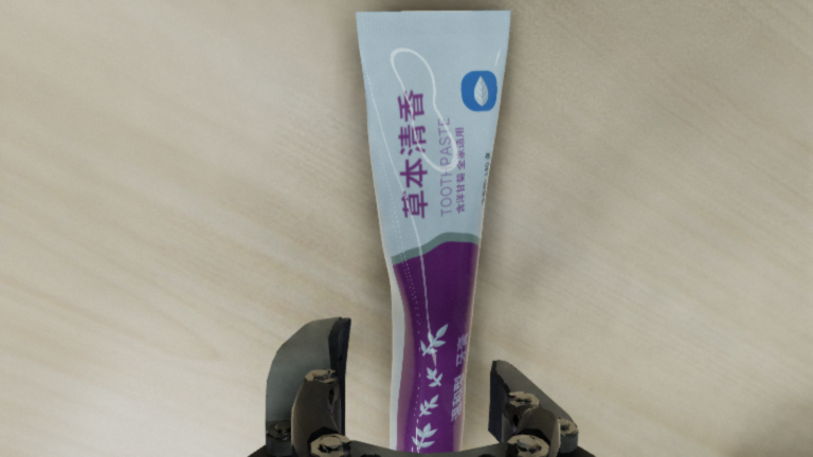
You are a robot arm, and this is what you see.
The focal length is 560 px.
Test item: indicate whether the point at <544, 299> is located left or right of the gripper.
right
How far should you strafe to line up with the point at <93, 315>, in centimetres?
12.4cm left
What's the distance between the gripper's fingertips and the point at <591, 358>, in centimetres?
7.1cm
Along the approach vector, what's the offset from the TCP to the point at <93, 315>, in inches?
0.4in
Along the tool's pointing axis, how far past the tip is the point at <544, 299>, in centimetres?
0.9cm
